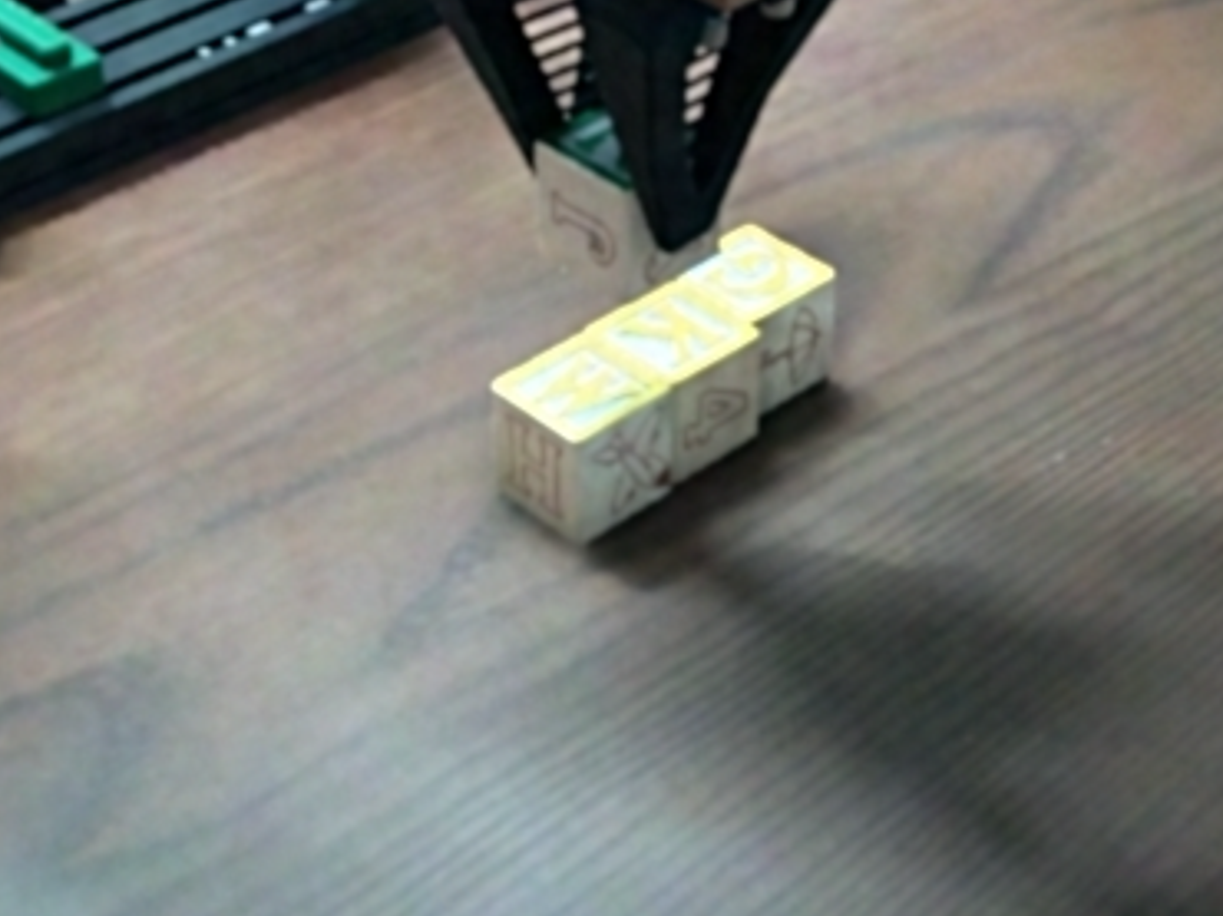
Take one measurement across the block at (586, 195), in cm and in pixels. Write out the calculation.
Real size ≈ 4.1 cm
Opposite edges: (535, 149), (677, 278)
Size in the image = √((677 − 535)² + (278 − 149)²) = 192 px
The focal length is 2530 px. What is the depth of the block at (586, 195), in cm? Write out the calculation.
Distance = focal length × real size ÷ size in the image = 2530 × 4.1 ÷ 192 = 54.0 cm
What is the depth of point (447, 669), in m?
0.542
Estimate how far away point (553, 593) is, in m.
0.562
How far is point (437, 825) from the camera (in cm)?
50.6
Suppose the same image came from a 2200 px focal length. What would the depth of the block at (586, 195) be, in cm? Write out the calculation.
Distance = focal length × real size ÷ size in the image = 2200 × 4.1 ÷ 192 = 47.0 cm
